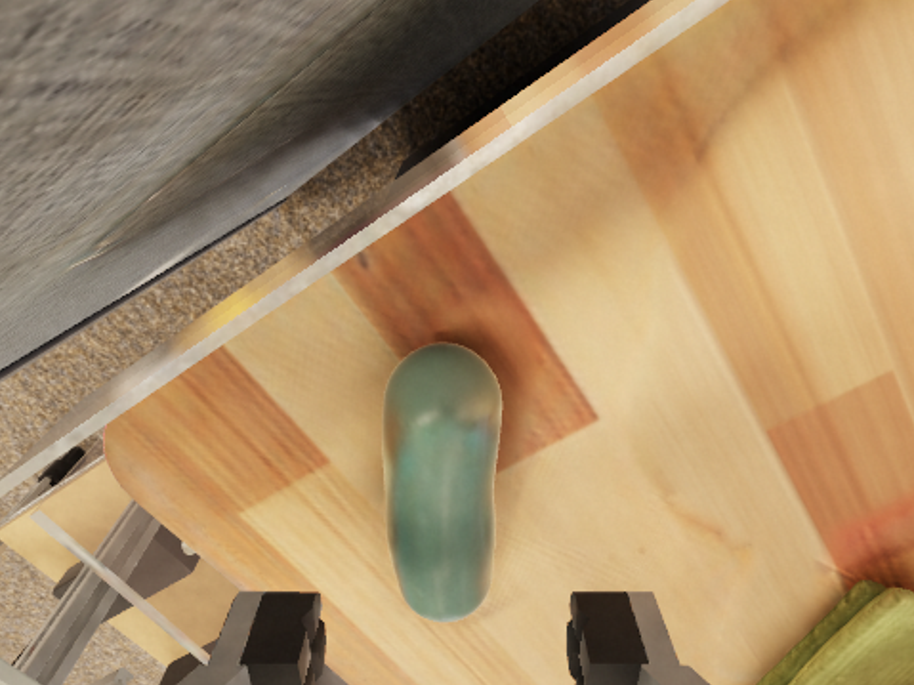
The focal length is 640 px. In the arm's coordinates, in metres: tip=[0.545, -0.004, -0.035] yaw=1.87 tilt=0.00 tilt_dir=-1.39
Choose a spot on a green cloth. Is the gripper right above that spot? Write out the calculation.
Green cloth: at (886, 628)
Going straight down, the gripper lands at: (447, 559)
Offset right in the picture ≈ 0.112 m
Offset up in the picture ≈ -0.037 m
Picture right, in the arm's axes = (cos(yaw), sin(yaw)) = (cos(1.87), sin(1.87)) = (-0.295, 0.956)
Picture up, in the arm's axes = (-sin(yaw), cos(yaw)) = (-0.956, -0.295)
Move = offset right × picture right + offset up × picture up = 0.112 × (-0.295, 0.956) + (-0.037) × (-0.956, -0.295) = (0.002, 0.118) m
Target = tip + move = (0.545, -0.004) + (0.002, 0.118) = (0.547, 0.114) m
Length of the move = √(0.002² + 0.118²) = 0.118 m
Lined up (within 0.02 m)? 0.118 ≥ 0.02, so no
